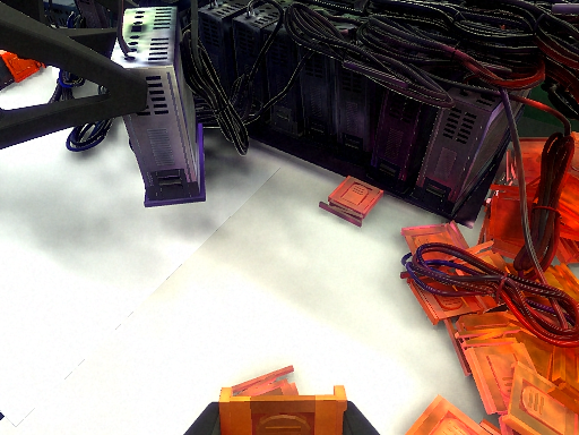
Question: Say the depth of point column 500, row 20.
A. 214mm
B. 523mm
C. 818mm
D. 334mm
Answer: A

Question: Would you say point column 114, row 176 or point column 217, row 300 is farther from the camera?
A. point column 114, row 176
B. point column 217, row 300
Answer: A

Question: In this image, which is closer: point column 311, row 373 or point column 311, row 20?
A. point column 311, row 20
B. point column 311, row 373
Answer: B

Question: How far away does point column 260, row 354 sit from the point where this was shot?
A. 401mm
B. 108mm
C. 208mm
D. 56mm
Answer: C

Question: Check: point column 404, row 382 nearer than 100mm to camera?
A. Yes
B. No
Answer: B

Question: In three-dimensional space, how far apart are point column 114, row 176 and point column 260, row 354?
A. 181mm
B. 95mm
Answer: A

